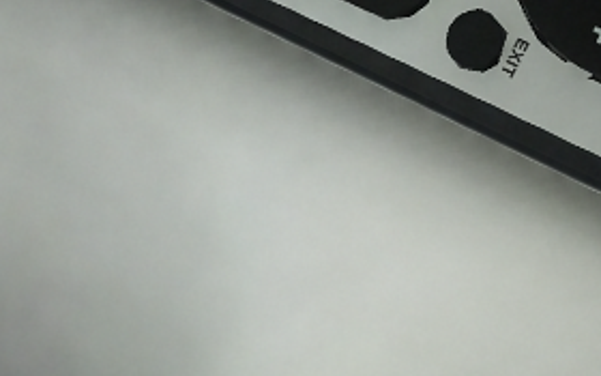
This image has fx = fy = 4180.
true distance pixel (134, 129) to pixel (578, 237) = 5.4 centimeters.
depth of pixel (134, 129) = 48.1 centimeters.
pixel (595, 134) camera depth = 44.4 centimeters.
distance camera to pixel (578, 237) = 46.4 centimeters.
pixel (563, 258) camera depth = 46.4 centimeters.
